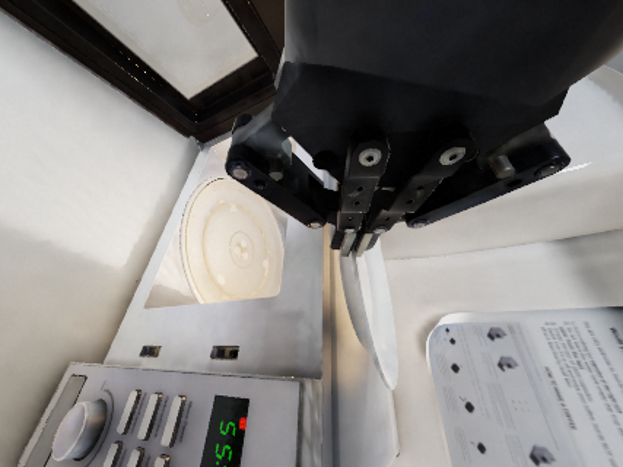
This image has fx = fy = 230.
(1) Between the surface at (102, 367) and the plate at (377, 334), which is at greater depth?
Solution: The plate at (377, 334).
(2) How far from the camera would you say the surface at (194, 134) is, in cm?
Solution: 37.5 cm.
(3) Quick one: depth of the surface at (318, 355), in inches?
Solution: 5.6 in.
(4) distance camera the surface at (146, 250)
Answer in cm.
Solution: 29.3 cm.
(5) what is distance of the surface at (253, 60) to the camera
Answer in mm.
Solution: 291 mm.
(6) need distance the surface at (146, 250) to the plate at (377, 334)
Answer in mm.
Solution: 304 mm.
